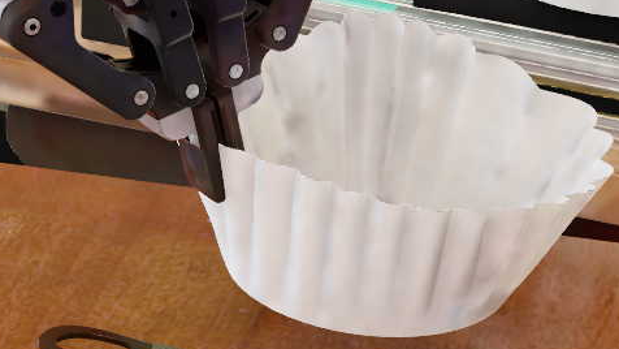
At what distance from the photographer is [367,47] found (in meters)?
0.905

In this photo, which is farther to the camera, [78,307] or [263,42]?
[78,307]

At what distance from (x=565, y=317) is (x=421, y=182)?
72 mm

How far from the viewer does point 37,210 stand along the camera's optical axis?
3.022 feet

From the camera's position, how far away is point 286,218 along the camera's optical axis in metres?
0.792

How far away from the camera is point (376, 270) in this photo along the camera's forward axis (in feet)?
2.568

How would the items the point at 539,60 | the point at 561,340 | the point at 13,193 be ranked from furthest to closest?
the point at 539,60, the point at 13,193, the point at 561,340

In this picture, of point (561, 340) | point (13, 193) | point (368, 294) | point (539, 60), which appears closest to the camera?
point (368, 294)

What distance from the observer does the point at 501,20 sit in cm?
112.2

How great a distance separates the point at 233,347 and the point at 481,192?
11.0 centimetres

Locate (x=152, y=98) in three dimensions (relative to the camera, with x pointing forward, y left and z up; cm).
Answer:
(77.2, 4.9, 2.4)

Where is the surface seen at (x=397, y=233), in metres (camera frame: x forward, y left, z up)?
(0.776, -0.028, -0.019)

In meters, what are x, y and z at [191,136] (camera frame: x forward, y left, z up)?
(0.808, 0.039, 0.013)

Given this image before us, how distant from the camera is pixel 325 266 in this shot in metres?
0.791

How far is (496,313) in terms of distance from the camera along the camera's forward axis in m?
0.867

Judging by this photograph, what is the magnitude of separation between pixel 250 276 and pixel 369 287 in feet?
0.154

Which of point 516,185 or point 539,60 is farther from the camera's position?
point 539,60

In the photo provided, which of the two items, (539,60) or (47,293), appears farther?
(539,60)

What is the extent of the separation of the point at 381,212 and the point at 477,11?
0.368 meters

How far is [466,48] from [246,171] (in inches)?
5.21

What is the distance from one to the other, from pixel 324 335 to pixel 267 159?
2.94 inches

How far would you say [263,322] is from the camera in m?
0.850

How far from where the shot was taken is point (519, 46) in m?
1.099
